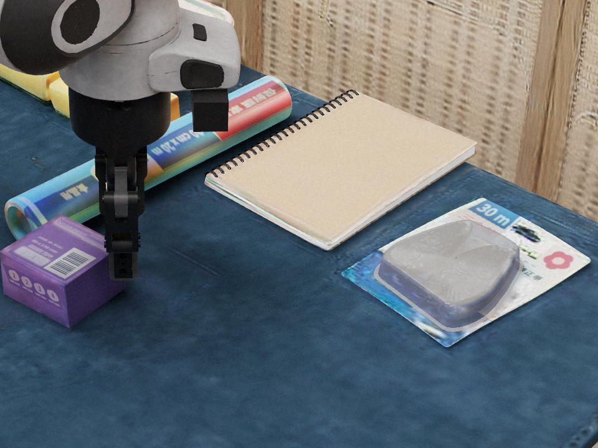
Q: What's the range from the camera to the purple box seen at [42, 275] (inches)?
A: 45.3 inches
Q: What's the as-the-crow-flies distance from the spot at pixel [58, 51] to the tan spiral notebook seen at [378, 170] (inches)?
A: 18.0 inches
Q: Q: distance between the purple box seen at [42, 275] and the spot at pixel [471, 142] (inches)?
A: 17.2 inches
Q: Relative to the camera, is the spot at pixel [118, 76] farther off than the spot at pixel [42, 227]?
A: nope
Q: What distance is the tan spiral notebook seen at [378, 170] from the camera at (inches)?
A: 52.6 inches
Q: Give me the depth of the spot at pixel [58, 51]. (Unit: inches)
A: 37.1 inches
